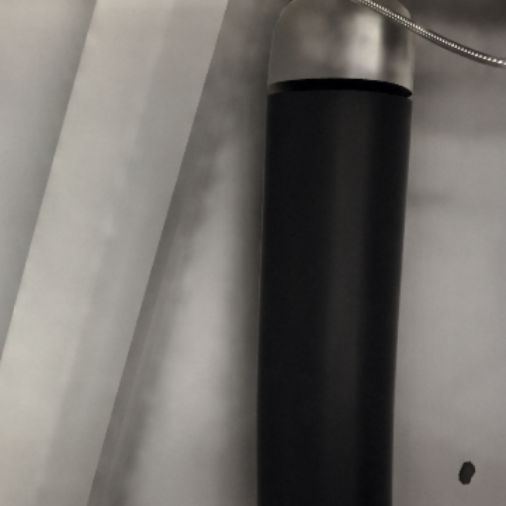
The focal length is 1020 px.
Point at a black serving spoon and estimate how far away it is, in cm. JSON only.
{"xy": [309, 457], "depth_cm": 17.7}
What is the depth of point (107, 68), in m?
0.175
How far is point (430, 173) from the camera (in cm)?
19.6
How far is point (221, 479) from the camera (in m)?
0.208
